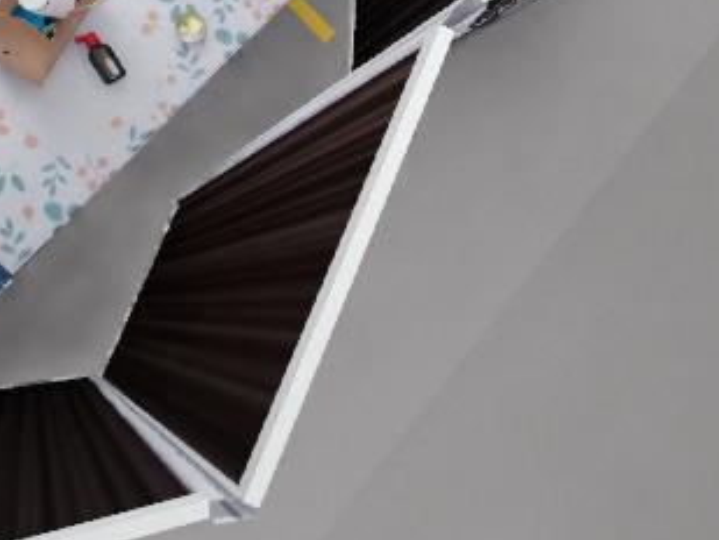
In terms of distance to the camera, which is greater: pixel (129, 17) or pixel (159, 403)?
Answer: pixel (129, 17)
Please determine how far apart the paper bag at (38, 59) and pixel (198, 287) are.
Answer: roughly 0.50 metres
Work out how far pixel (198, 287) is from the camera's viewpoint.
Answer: roughly 1.63 metres
